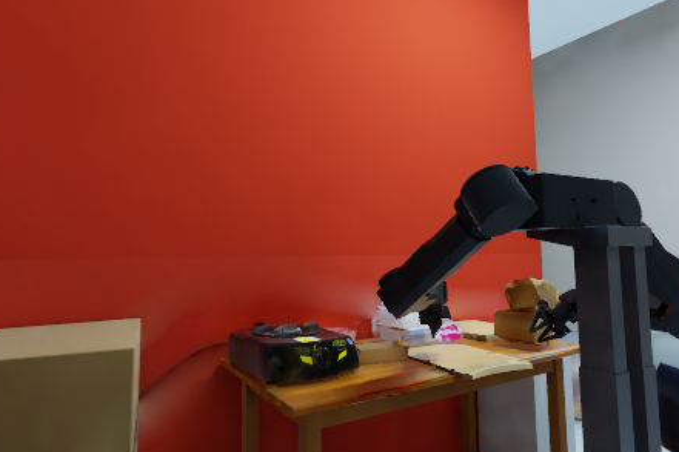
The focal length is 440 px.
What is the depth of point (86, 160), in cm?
137.5
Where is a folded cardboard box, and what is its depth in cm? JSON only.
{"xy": [527, 288], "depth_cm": 171.9}
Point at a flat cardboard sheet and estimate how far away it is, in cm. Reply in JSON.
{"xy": [464, 360], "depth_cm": 137.4}
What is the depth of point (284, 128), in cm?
174.2
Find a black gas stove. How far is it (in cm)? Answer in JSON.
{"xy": [325, 354], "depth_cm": 123.5}
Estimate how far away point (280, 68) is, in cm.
175.7
